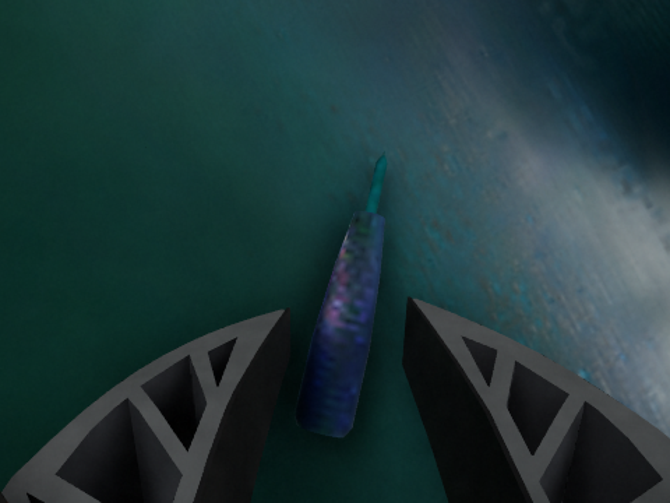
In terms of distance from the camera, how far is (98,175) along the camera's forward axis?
136 mm

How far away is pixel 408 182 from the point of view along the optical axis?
0.138 meters

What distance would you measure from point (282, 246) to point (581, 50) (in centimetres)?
8.1

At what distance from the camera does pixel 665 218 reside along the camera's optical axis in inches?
5.45

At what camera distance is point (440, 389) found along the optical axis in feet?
0.327

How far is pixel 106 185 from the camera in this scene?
13.5cm

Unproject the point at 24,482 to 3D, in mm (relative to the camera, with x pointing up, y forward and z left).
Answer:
(-26, 67, 34)

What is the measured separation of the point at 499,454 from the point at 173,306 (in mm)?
82

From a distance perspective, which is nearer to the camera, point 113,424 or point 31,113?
point 113,424

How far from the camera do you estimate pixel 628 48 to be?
142mm

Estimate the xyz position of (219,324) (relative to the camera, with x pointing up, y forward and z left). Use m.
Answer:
(-0.016, 0.134, 0.025)

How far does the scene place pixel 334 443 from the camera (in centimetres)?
13.2

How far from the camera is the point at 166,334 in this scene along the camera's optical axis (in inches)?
5.24

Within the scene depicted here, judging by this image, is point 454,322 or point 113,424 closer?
point 113,424

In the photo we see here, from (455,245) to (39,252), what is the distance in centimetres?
9.2

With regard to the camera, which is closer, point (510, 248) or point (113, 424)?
point (113, 424)

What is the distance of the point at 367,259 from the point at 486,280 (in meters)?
0.029
